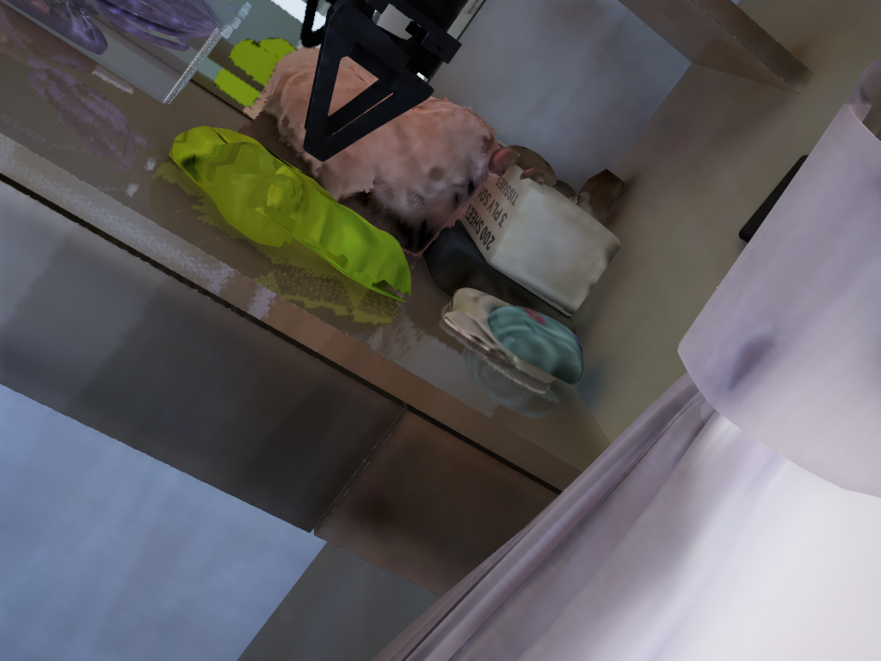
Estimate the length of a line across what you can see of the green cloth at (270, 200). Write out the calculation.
True size ≈ 17.5 cm
Opposite edges: (176, 136), (405, 293)
Apparent size = √((405 - 176)² + (293 - 136)²) = 278 px
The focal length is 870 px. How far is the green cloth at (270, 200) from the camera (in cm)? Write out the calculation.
Depth = focal length · true size / apparent size = 870 · 17.5 / 278 = 54.8 cm
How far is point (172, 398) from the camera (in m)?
0.487
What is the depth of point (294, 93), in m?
0.712
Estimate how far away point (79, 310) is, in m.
0.459
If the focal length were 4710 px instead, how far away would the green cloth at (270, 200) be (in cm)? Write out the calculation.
Depth = focal length · true size / apparent size = 4710 · 17.5 / 278 = 296.5 cm
